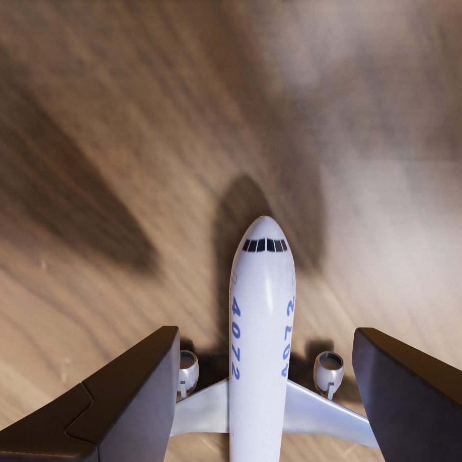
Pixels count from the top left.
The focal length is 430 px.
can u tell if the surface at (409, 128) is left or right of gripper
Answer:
Right
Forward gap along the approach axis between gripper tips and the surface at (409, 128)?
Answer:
0.9 cm
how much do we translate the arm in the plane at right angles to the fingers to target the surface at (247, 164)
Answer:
Left: 0.5 cm; up: 4.4 cm
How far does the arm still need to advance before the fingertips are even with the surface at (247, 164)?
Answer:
1.2 cm
